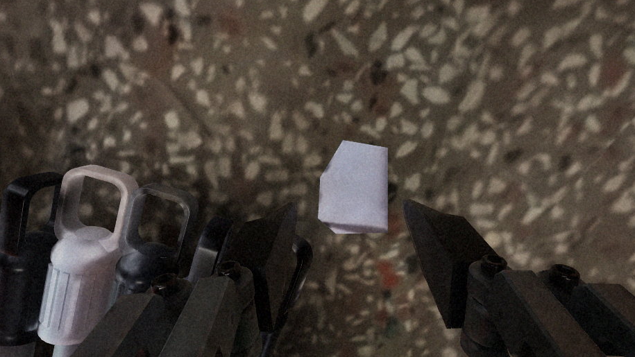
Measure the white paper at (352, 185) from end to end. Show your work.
True span ≈ 4.6 cm
Edges: (352, 142), (352, 233)
Span in the image = 233 − 142 = 91 px
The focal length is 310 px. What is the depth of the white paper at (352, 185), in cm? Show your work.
Distance from the camera = focal length × true span / span in the image = 310 × 4.6 / 91 = 15.7 cm
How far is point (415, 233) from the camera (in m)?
0.116
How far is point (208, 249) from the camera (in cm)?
13.5
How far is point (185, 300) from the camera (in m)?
0.067
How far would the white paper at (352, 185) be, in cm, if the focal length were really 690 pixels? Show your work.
Distance from the camera = focal length × true span / span in the image = 690 × 4.6 / 91 = 34.9 cm
